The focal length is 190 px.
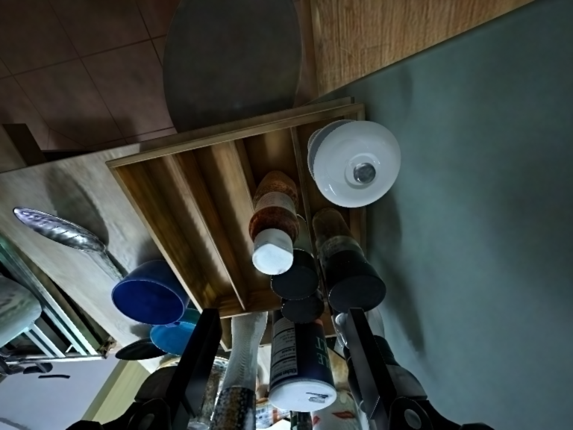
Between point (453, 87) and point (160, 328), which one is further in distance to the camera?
point (160, 328)

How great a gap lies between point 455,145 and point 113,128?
1483 mm

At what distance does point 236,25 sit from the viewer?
40.3 centimetres

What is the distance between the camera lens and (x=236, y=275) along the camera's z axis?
0.301 m

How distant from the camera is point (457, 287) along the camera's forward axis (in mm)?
119

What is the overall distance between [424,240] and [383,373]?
10.4 centimetres

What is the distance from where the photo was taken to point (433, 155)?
0.119 meters

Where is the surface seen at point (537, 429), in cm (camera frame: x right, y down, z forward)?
(11.4, 9.8, 8.7)

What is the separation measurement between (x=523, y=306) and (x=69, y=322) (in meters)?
0.712

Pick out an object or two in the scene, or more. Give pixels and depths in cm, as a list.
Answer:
- dark blue bowl (148, 297): 34.6 cm
- salt grinder (247, 365): 26.8 cm
- steel spoon (94, 242): 30.0 cm
- brown bottle (273, 190): 19.0 cm

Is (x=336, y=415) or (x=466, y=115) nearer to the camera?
(x=466, y=115)

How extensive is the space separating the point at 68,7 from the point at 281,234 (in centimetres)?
149.2

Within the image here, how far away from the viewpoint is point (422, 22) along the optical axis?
0.877 metres

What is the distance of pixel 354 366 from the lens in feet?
0.309

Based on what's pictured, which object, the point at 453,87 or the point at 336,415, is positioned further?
the point at 336,415

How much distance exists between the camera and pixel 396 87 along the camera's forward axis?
142mm

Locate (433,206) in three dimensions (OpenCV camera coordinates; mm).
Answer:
(98, -6, 128)

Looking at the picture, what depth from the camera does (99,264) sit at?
32.4cm
